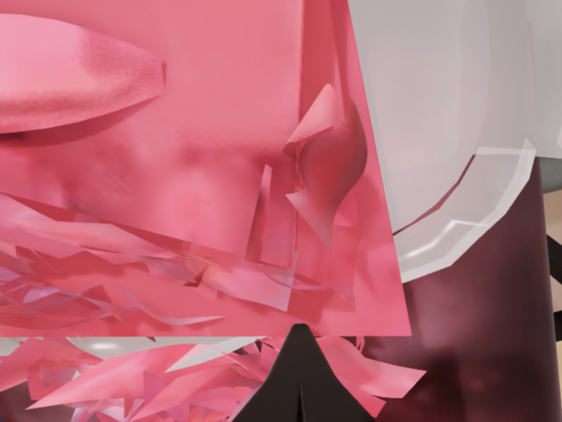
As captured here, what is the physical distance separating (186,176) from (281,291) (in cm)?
3.7

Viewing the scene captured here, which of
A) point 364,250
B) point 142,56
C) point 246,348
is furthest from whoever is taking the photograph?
point 246,348

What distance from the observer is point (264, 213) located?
7.7cm

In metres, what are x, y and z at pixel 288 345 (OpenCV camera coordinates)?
(0.002, 0.034, 0.093)

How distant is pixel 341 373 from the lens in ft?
0.408

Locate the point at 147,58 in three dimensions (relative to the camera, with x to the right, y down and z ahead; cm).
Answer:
(-2.6, -3.0, 7.1)

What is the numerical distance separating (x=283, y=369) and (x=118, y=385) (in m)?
0.056

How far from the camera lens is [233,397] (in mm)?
130

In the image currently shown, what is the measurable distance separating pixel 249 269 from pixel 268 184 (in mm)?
29

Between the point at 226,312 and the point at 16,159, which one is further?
the point at 226,312

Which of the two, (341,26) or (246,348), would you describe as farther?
(246,348)

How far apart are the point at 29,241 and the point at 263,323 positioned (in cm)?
6.5

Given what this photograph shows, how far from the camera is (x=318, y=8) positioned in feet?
0.276

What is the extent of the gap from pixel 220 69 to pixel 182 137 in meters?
0.016

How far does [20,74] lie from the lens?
6.9 cm

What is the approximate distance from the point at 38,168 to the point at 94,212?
14 mm

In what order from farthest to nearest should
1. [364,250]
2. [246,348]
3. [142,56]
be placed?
[246,348], [364,250], [142,56]

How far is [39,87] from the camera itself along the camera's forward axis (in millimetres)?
70

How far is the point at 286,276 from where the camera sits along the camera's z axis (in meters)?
0.090

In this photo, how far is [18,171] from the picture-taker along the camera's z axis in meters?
0.078

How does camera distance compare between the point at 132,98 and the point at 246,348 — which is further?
the point at 246,348

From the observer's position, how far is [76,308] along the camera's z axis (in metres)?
0.107

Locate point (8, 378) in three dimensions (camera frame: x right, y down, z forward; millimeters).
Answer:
(-73, 45, 105)
